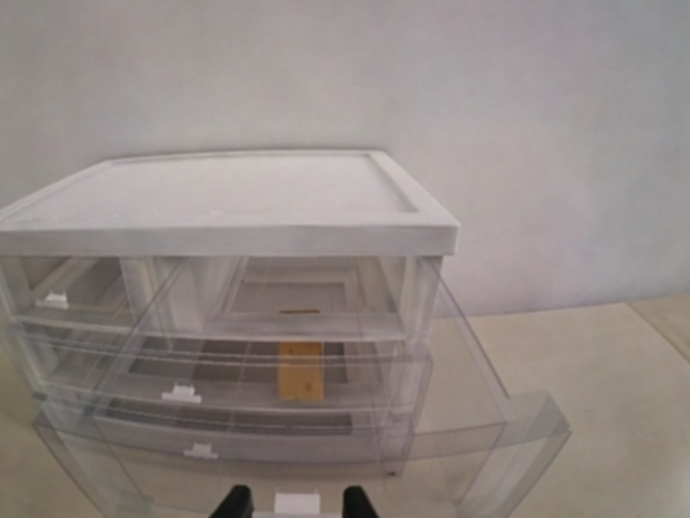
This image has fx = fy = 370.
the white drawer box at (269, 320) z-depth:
9.3 inches
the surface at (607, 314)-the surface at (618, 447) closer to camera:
The surface at (618, 447)
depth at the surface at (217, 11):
12.9 inches
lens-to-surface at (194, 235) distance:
7.2 inches
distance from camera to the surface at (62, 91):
13.4 inches
